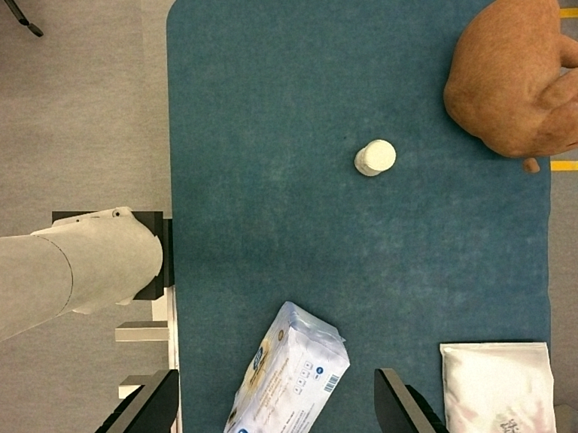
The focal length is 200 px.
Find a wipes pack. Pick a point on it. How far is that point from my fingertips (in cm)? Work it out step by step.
Where the fingertips would meet: at (277, 376), depth: about 9.2 cm
Wipes pack: at (302, 380), depth: about 29.2 cm
Ahead = object depth - fingertip depth = 29.2 - 9.2 = 20.0 cm
Right of the fingertips: about 2.5 cm
Down from the fingertips: about 16.6 cm
Distance = sqrt(ahead^2 + right^2 + down^2) = sqrt(20.0^2 + 2.5^2 + 16.6^2) = 26.1 cm
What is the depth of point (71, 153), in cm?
117.1
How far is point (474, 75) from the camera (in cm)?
29.8
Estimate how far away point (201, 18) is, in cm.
38.5
